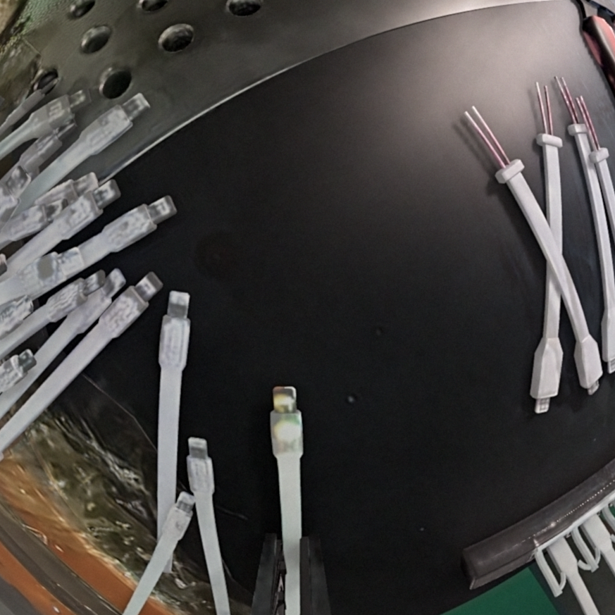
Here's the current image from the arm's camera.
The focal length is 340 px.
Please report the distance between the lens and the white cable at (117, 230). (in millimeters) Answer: 88 mm
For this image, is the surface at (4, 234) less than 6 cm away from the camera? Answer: Nope
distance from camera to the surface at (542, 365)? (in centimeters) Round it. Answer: 10 cm
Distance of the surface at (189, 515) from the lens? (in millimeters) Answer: 101 mm
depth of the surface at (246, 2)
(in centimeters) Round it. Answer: 9 cm
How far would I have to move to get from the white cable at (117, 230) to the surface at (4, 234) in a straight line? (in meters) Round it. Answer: 0.04 m
